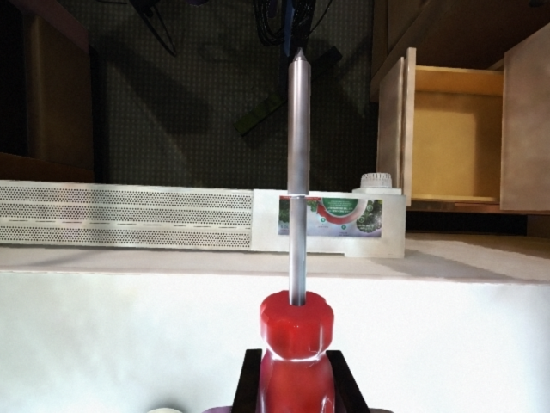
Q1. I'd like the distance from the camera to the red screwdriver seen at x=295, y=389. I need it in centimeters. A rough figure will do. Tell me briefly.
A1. Somewhere near 7 cm.

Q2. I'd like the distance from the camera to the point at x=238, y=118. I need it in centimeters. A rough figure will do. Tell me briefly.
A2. Somewhere near 101 cm.

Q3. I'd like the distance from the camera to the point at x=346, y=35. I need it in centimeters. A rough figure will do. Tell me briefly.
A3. Somewhere near 101 cm.

